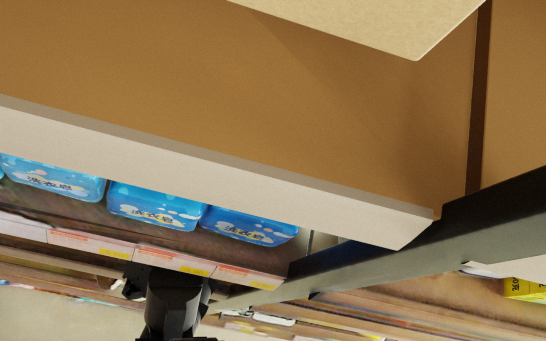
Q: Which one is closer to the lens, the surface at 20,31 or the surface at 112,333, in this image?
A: surface at 20,31
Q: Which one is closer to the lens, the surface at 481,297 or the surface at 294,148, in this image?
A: surface at 294,148
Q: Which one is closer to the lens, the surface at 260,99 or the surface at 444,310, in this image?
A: surface at 260,99
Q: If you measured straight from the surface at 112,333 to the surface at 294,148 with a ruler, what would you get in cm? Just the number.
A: 163.1
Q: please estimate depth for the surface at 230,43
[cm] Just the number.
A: 30.2
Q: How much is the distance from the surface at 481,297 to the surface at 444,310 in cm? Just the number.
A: 4.9
